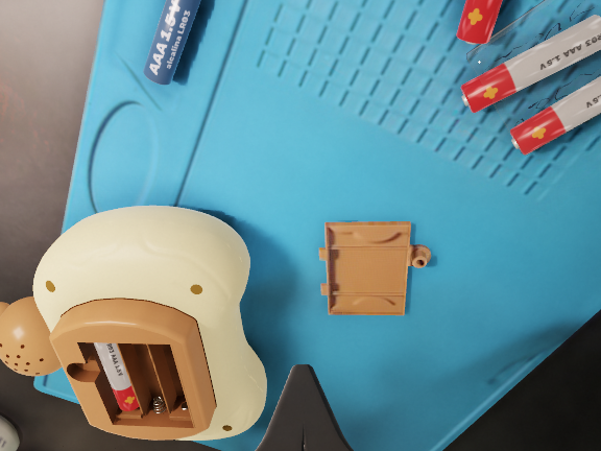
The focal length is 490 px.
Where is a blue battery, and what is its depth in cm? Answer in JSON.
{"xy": [160, 61], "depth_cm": 16.4}
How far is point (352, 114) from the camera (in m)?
0.178
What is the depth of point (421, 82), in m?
0.170
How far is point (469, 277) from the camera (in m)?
0.215
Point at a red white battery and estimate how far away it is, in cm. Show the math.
Position in the image: (478, 16)
Endpoints: (462, 14), (494, 24)
Span in the image = sqrt((494 - 462)^2 + (24 - 14)^2) = 34 px
Physical span ≈ 1.0 cm
Distance from the camera = focal length * physical span / span in the image = 490 * 1.0 / 34 = 14.4 cm
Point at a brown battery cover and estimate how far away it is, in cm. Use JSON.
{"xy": [363, 283], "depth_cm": 22.0}
